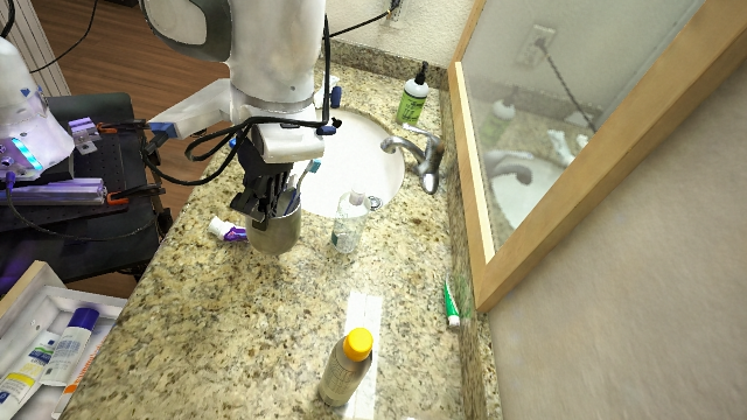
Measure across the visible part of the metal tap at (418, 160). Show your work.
True size: about 15.9 cm
Endpoints: (392, 135), (438, 179)
Apparent size = sqrt((438 - 392)^2 + (179 - 135)^2) = 64 px
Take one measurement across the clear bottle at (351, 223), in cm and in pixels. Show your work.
True size: about 5.4 cm
Endpoints: (335, 219), (363, 227)
Apparent size = sqrt((363 - 335)^2 + (227 - 219)^2) = 29 px
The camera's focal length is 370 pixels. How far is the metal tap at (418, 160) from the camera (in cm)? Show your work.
Distance from the camera = focal length * true size / apparent size = 370 * 15.9 / 64 = 91.9 cm
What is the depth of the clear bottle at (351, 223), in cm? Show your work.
Distance from the camera = focal length * true size / apparent size = 370 * 5.4 / 29 = 68.9 cm
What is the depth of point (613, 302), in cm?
35.9
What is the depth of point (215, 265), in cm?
64.2
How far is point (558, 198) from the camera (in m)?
0.446
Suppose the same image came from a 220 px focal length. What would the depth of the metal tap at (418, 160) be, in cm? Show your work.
Distance from the camera = focal length * true size / apparent size = 220 * 15.9 / 64 = 54.7 cm
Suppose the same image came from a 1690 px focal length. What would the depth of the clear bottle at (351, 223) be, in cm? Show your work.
Distance from the camera = focal length * true size / apparent size = 1690 * 5.4 / 29 = 314.7 cm
